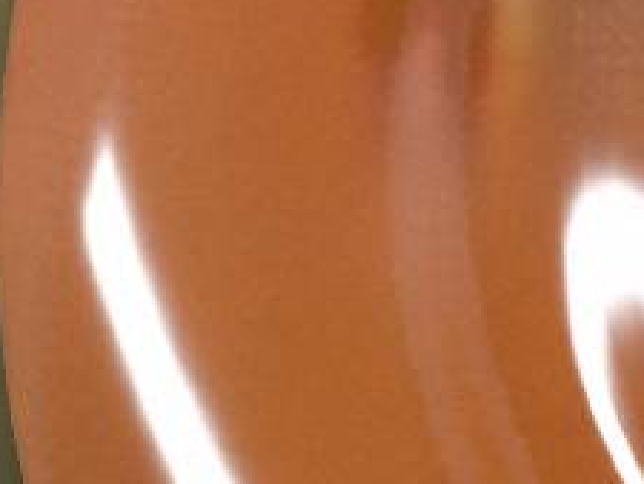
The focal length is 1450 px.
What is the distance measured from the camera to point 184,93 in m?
0.134

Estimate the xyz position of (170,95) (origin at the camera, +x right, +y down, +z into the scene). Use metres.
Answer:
(-0.014, -0.013, 0.134)

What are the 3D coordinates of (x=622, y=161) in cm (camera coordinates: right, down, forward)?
(2.9, -0.8, 13.9)

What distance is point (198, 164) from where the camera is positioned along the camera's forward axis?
133 millimetres

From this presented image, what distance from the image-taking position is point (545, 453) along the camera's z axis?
13.4 centimetres

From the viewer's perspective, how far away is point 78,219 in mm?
132

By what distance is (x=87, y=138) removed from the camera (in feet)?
0.436

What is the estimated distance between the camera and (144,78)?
0.134 m

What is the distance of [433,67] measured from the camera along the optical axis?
0.455ft

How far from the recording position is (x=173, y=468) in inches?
5.06

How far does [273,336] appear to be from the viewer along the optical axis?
132 mm

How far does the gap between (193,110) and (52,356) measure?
0.025 m

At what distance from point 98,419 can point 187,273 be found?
0.049ft

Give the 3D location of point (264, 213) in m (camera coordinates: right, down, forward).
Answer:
(-0.005, -0.003, 0.133)

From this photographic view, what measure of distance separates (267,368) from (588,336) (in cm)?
3.1

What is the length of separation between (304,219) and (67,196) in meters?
0.021
